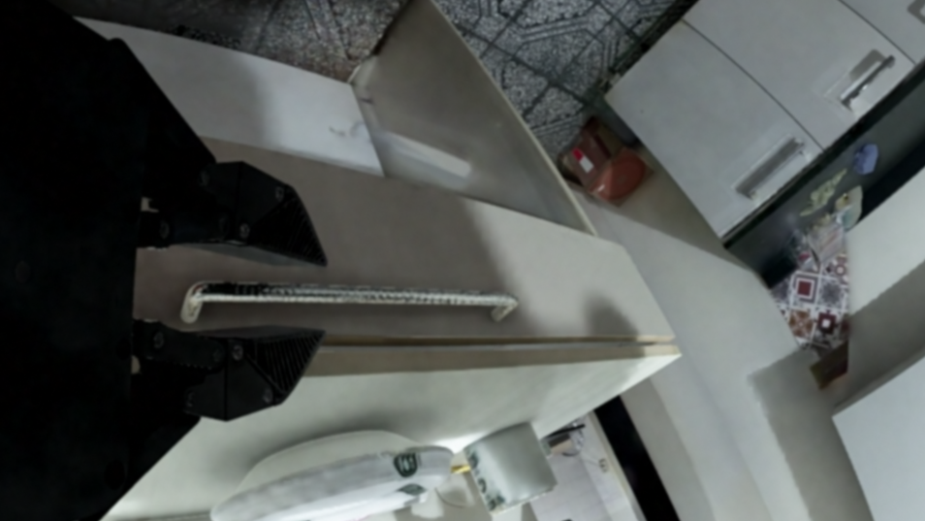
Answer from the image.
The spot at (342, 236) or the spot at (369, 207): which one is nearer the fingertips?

the spot at (342, 236)

